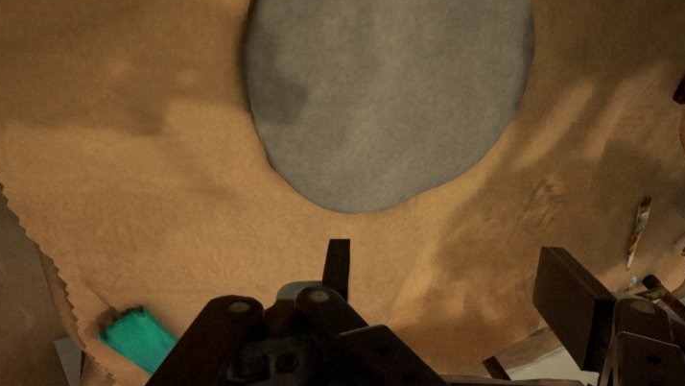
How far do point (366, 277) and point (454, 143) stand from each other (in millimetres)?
124

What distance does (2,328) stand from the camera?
1283 millimetres

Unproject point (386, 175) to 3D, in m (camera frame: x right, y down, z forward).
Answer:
(0.026, -0.010, 0.292)

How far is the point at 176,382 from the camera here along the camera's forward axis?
0.088 m

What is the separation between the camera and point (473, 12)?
0.243m

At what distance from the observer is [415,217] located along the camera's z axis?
0.343 metres

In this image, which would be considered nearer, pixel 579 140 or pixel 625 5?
pixel 625 5

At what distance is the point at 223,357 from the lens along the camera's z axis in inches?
3.77

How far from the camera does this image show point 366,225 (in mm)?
331

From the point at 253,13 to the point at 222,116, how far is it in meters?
0.053

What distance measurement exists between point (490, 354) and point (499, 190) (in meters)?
0.159

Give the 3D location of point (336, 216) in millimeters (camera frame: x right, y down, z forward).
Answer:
(-4, 15, 312)

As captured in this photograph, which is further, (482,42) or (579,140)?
(579,140)

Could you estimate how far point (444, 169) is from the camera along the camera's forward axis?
0.314m

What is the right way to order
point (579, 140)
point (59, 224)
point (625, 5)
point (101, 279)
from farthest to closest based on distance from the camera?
1. point (579, 140)
2. point (625, 5)
3. point (101, 279)
4. point (59, 224)

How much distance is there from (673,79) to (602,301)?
31.9 cm

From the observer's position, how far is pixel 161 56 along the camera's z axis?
0.688 feet
